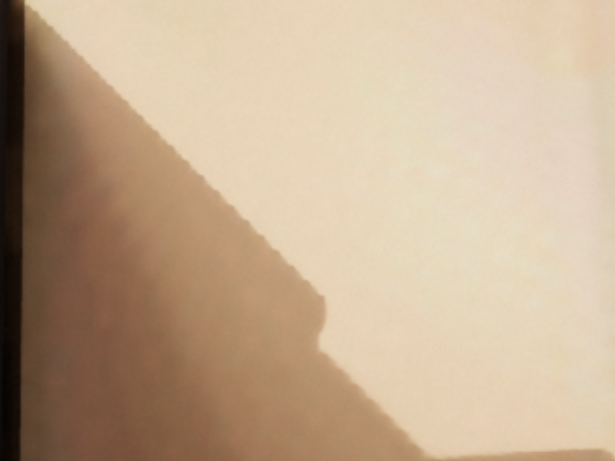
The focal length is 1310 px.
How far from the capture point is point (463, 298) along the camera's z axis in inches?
2.45

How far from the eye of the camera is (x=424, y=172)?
0.209 feet

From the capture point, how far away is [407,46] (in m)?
0.065

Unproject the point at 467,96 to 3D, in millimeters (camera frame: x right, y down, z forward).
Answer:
(8, -7, 64)

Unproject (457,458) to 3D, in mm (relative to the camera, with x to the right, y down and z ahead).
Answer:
(7, 11, 61)

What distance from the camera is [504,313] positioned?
2.45 inches

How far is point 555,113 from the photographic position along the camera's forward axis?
0.210 ft

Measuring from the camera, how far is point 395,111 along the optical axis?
0.211 feet

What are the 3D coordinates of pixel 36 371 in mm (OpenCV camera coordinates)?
(-13, 7, 62)

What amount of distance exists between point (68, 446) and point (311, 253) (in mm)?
14

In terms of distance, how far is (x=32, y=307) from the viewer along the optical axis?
0.207ft

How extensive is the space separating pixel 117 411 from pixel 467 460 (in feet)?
0.054

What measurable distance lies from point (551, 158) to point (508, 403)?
0.47 inches

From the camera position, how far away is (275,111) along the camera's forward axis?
0.212ft

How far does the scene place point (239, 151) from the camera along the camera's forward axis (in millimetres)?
64
